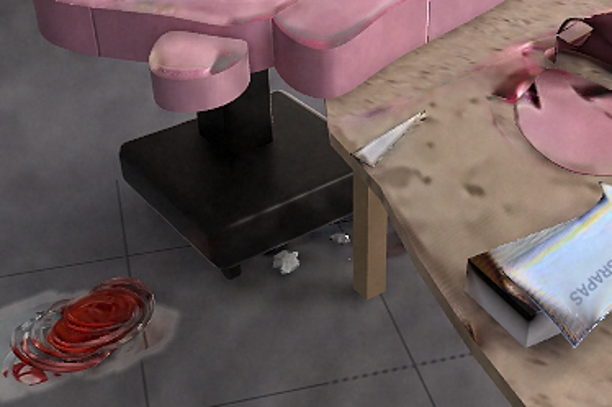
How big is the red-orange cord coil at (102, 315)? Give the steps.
Real size ≈ 35.6 cm
Edge pixels: (27, 364), (147, 287)
Apparent size = √((147 - 27)² + (364 - 287)²) = 143 px
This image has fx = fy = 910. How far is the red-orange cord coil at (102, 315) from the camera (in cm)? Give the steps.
Distance = focal length · real size / apparent size = 910 · 35.6 / 143 = 226.5 cm
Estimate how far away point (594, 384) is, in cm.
77.8
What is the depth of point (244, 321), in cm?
229.0
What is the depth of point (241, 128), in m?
2.478
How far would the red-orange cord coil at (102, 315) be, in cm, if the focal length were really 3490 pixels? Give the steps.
Distance = focal length · real size / apparent size = 3490 · 35.6 / 143 = 868.8 cm
